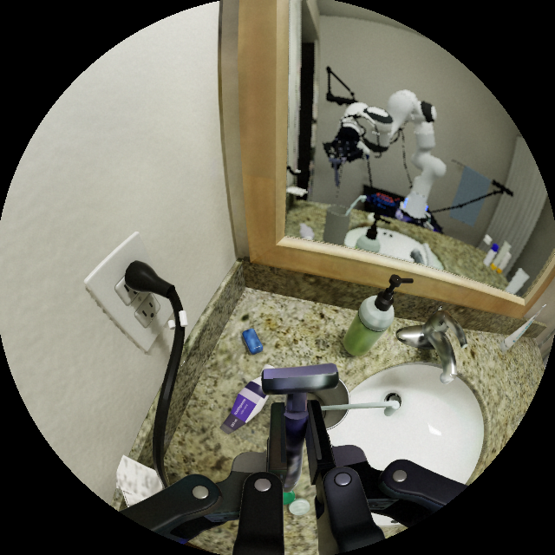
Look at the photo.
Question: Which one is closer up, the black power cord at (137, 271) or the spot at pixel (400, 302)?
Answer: That's the black power cord at (137, 271).

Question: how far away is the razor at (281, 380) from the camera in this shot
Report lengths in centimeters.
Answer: Somewhere near 7.1 cm.

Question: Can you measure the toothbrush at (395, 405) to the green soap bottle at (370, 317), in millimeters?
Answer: 149 mm or so.

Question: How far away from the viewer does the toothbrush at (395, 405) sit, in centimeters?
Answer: I'd estimate 12.4 cm.

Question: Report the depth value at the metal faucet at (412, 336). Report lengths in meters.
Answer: 0.332 m or so.

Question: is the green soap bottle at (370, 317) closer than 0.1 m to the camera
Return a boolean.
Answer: False

